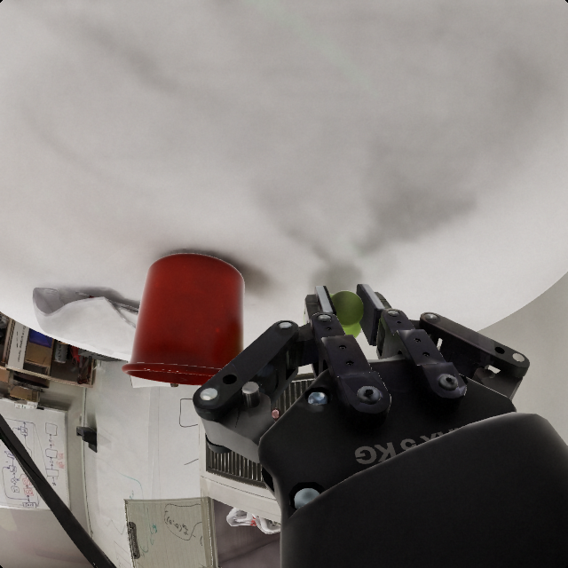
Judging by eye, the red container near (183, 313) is 6 in from the camera.
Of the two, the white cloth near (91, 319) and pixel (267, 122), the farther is the white cloth near (91, 319).
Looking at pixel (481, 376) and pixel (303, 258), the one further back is pixel (303, 258).
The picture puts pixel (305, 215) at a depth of 6 in.
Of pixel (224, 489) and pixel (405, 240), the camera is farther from pixel (224, 489).
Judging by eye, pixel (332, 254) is 8 in from the camera.
